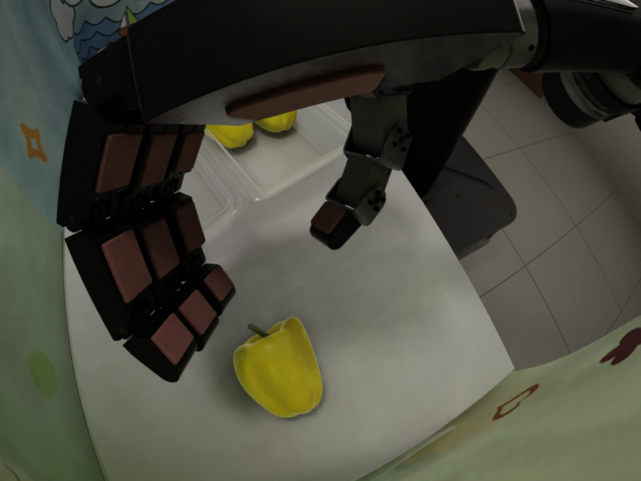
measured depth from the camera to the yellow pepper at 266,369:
23cm
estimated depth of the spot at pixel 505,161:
153cm
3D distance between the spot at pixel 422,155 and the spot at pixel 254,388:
61cm
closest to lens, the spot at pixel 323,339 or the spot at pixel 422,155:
The spot at pixel 323,339
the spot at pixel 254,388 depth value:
24cm
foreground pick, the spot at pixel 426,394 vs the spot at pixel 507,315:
The spot at pixel 426,394
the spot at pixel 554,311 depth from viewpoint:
114cm
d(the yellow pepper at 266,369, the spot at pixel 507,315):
123cm
